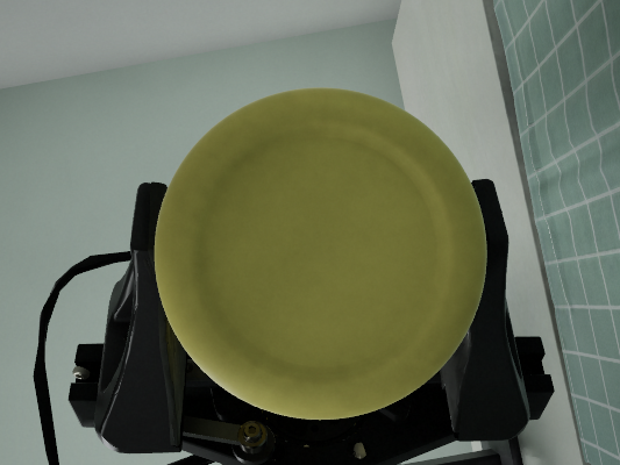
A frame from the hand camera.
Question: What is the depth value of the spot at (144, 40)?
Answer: It's 126.8 centimeters away.

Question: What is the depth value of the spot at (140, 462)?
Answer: It's 139.8 centimeters away.

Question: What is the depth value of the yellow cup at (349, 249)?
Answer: It's 13.3 centimeters away.

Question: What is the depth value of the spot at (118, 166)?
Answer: It's 140.1 centimeters away.

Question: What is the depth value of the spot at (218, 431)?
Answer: It's 22.9 centimeters away.

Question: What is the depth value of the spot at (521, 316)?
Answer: It's 82.8 centimeters away.

